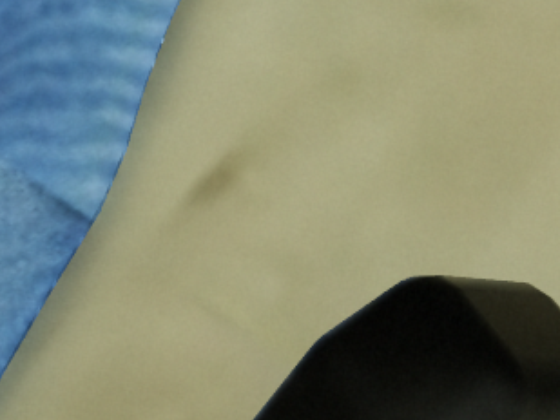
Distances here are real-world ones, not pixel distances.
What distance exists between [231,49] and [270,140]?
0.83 inches

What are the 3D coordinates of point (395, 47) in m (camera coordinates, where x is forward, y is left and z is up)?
(0.444, -0.020, 0.029)

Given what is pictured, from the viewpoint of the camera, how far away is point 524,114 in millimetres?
434

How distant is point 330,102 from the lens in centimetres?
43.9

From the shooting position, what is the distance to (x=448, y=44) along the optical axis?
1.456 feet

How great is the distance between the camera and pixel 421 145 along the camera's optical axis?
43.2 cm

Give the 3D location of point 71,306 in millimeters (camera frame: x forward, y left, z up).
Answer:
(419, 35, -16)

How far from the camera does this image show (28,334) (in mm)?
417

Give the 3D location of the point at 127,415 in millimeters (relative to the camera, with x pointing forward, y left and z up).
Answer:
(407, 25, -33)

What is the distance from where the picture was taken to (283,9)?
450 mm

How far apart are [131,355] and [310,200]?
4.2cm

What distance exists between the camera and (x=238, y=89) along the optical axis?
17.38 inches

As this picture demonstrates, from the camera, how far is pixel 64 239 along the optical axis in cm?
42.2

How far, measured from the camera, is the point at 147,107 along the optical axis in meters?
0.441
